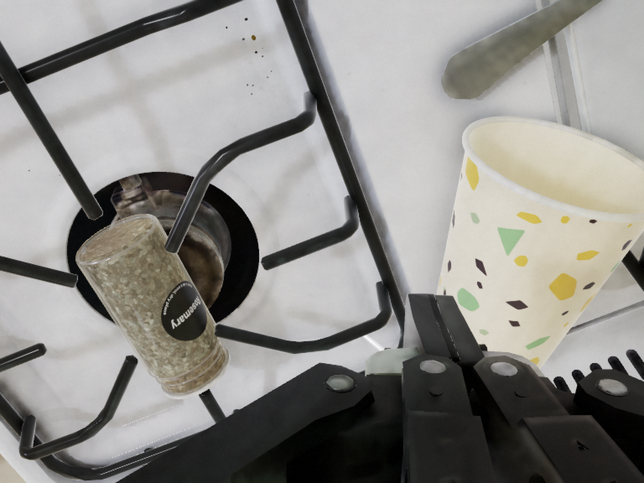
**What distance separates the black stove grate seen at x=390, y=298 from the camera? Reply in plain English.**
Somewhere near 35.7 cm.

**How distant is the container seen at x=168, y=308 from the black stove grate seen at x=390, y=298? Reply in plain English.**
Approximately 12.3 cm.

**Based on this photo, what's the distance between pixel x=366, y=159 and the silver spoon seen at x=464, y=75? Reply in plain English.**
Around 6.1 cm, point to point.

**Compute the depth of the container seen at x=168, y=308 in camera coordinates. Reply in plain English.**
I'd say 30.2 cm.

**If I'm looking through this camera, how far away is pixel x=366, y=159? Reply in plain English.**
31.6 cm, roughly.

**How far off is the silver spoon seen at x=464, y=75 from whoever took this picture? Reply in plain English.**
Depth: 29.7 cm.

